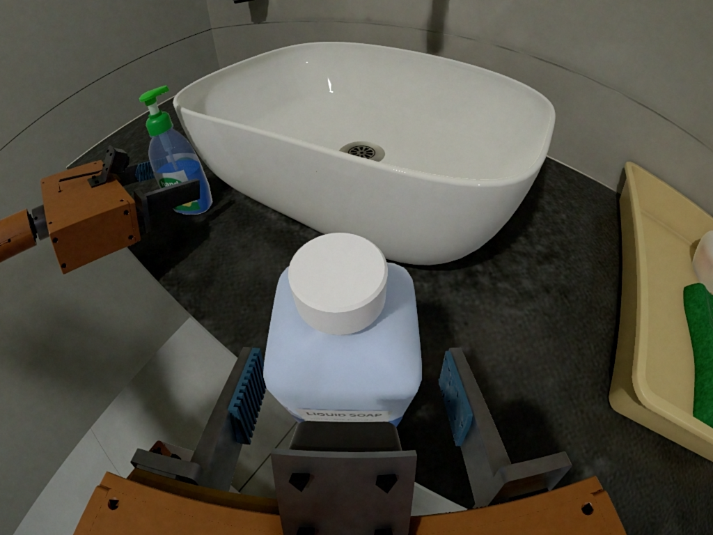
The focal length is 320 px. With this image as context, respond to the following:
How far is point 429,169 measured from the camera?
0.383 m

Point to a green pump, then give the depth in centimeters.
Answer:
(159, 122), 26.7 centimeters

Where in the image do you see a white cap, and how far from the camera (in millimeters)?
(338, 285), 99 millimeters

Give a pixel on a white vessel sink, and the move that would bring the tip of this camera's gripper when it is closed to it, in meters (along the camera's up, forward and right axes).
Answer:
(342, 155), offset (0.124, 0.054, -0.007)

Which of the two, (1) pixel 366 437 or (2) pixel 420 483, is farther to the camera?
(2) pixel 420 483

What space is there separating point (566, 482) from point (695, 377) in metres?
0.230

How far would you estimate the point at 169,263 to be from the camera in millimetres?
318

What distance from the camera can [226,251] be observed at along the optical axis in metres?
0.327

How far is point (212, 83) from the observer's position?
15.10 inches

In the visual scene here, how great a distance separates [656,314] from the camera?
25.8cm

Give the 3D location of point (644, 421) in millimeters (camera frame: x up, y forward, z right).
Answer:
(-141, 180, 264)

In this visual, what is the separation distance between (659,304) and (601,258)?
4.02 inches

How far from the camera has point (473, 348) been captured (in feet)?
0.838

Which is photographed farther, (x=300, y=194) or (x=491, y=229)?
(x=300, y=194)

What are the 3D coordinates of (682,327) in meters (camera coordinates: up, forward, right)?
(-0.075, 0.243, 0.408)

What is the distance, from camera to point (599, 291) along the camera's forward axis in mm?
286

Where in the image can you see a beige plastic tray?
[665, 368]

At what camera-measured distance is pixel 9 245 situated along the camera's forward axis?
17.0 centimetres

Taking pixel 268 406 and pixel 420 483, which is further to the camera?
pixel 268 406

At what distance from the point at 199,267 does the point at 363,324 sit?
0.891ft

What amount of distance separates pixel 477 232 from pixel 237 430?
20.3 centimetres
